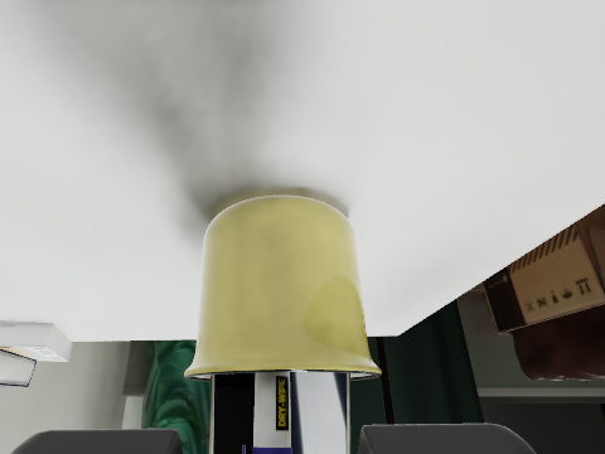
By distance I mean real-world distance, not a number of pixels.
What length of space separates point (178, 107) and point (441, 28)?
9.0 centimetres

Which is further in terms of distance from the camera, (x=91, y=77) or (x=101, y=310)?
(x=101, y=310)

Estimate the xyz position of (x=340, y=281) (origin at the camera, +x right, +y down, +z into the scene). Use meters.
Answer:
(0.017, 0.025, 0.168)

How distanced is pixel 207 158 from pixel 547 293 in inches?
79.27

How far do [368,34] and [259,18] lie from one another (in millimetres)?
33

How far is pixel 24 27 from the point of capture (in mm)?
97

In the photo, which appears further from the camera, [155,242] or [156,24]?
[155,242]

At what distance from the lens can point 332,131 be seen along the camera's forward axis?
5.81 inches

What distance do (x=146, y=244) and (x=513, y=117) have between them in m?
0.22

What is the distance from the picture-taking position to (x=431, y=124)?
148mm

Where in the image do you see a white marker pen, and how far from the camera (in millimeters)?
(271, 434), 138 millimeters

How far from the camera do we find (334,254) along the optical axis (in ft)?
0.57

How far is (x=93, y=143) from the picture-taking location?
0.471 ft

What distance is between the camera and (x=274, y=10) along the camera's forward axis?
100 mm

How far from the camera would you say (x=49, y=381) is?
4.872ft

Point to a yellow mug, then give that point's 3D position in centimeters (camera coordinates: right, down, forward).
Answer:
[284, 250], at (-0.9, 1.1, 16.3)

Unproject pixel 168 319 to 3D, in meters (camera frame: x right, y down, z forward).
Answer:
(-0.181, 0.124, 0.465)

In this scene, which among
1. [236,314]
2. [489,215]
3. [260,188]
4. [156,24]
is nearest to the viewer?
[156,24]

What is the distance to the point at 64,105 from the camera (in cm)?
12.4
